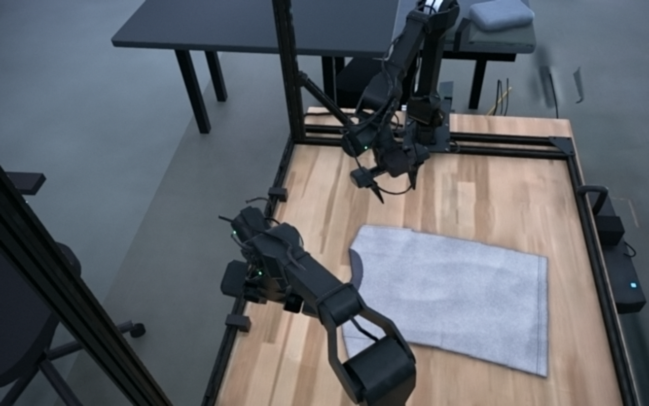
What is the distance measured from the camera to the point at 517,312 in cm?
103.9

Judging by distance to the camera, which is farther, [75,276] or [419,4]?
[419,4]

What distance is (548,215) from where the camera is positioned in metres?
1.22

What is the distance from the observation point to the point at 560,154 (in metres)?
1.33

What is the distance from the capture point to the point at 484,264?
1.12 metres

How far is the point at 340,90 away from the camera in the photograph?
2455mm

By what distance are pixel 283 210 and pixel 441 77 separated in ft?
6.48

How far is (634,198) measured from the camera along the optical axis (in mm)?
2217

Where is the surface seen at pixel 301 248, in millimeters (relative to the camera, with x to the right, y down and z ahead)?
(-32, 63, 696)

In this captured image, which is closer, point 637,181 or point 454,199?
point 454,199

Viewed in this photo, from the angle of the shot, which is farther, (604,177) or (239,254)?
(604,177)

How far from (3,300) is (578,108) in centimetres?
268.8

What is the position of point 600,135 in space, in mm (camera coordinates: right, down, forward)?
(1372, -334, 2507)

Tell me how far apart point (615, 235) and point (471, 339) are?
518 millimetres

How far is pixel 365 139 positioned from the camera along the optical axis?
3.523 ft

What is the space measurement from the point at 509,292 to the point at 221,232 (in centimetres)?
143.3

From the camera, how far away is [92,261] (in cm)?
216.4
